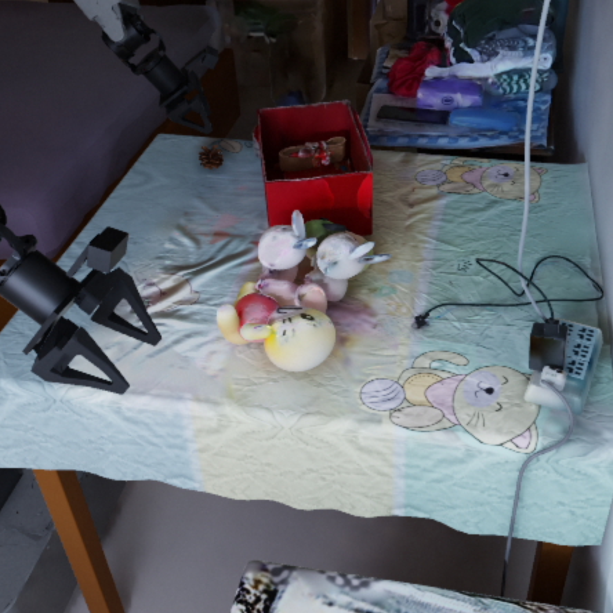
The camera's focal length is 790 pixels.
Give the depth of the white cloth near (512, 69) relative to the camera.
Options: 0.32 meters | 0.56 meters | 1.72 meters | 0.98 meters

1.72 meters

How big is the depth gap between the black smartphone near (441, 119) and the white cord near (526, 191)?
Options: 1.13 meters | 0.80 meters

0.80 meters

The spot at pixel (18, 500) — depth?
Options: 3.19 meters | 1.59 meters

1.59 meters

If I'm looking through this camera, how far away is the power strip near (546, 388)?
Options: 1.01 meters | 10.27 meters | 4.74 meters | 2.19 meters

1.01 meters

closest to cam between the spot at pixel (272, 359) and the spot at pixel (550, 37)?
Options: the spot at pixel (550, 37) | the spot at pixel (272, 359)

the spot at pixel (272, 359)

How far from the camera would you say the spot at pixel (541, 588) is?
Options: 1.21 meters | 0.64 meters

1.21 meters

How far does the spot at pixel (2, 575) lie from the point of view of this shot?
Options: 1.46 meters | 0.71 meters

1.46 meters

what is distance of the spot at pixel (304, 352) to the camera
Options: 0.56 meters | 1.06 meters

1.06 meters

